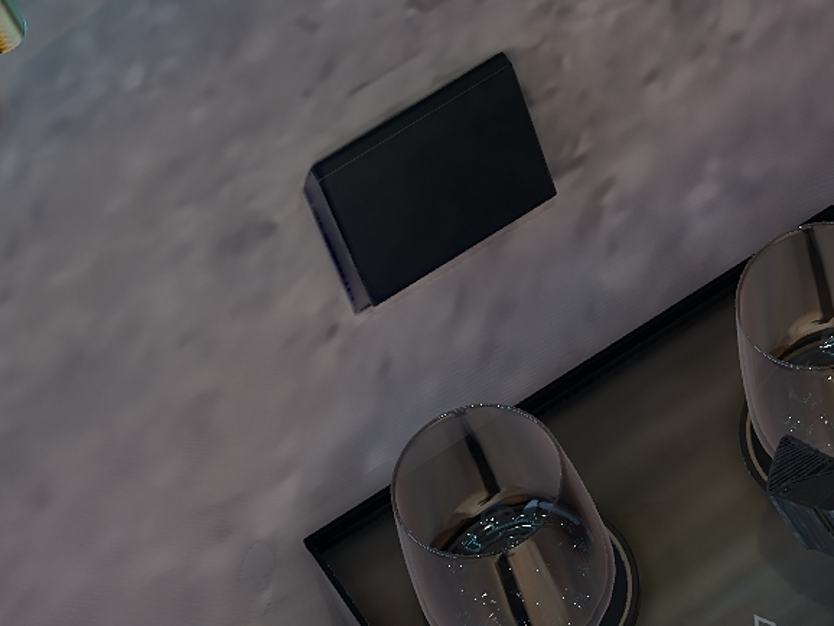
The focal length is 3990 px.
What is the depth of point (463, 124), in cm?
149.0
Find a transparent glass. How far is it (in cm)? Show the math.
Location: (497, 505)
Edge pixels: (394, 514), (598, 514)
Size in the image = 598 − 394 = 204 px
Physical size ≈ 8.0 cm
Distance = focal length × physical size / size in the image = 3990 × 8.0 / 204 = 156.5 cm
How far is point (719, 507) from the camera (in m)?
1.624
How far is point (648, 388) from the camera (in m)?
1.659
